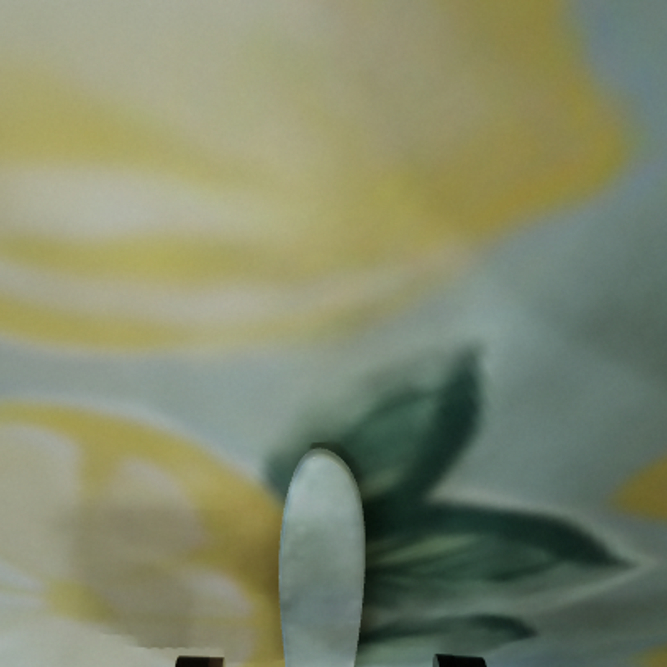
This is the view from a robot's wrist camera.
Depth estimate for the spot at pixel column 248, row 7, please. [mm]
About 60 millimeters.
how about the white plastic utensil at column 335, row 517, is it farther than 40 millimeters from the camera
Yes.
From where this photo was taken, how far away is the spot at pixel column 154, row 425? [mm]
About 89 millimeters.
